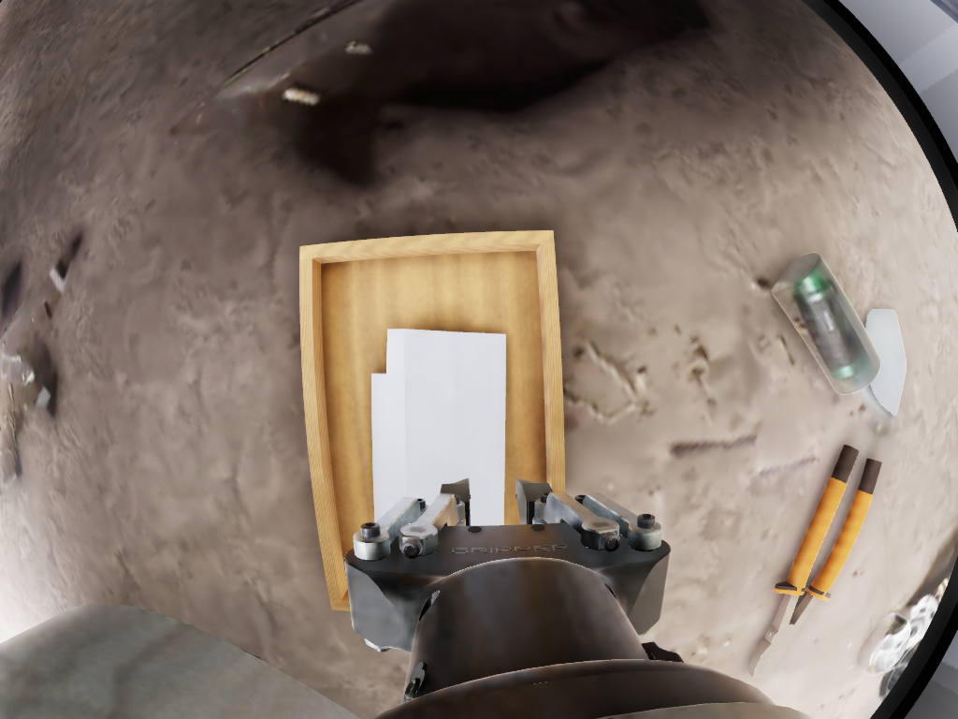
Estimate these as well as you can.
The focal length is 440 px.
- the translucent cylinder @ (842, 344) left/right from fingers (centimeters): 24.8 to the right
- lateral and vertical fingertip move to the orange handled pliers @ (827, 575) (centimeters): 28.4 to the right and 11.4 down
- the wooden tray @ (552, 456) lateral position vs fingertips (centimeters): 3.6 to the right
- the point at (825, 563) in-plane end effector correction (centimeters): 28.8 to the right and 10.7 down
